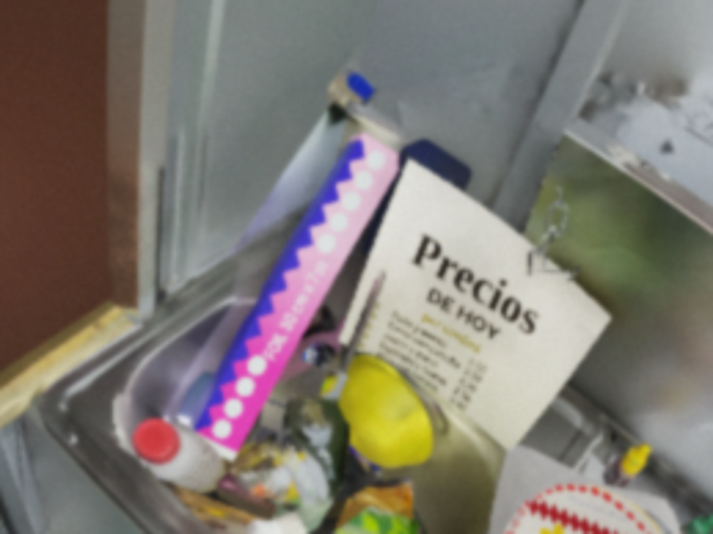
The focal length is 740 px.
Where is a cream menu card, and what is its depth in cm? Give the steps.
Pixel: (518, 361)
Opposite edges: (372, 248), (569, 375)
Span in the image = sqrt((569 - 372)^2 + (375 - 248)^2) = 234 px
True span ≈ 20.5 cm
Distance from the camera = focal length * true span / span in the image = 740 * 20.5 / 234 = 64.8 cm
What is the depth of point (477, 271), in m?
0.62
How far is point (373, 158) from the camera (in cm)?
67.3
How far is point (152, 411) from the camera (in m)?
0.71
